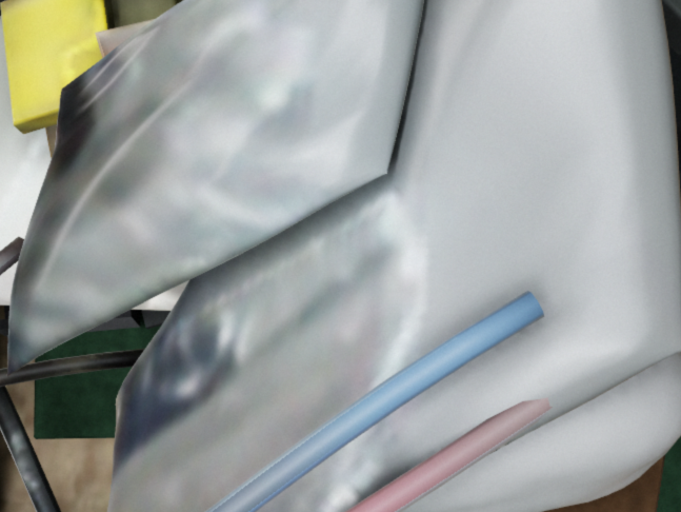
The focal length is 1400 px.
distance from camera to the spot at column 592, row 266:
17 centimeters
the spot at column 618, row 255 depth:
17 centimeters
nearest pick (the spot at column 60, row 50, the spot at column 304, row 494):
the spot at column 304, row 494
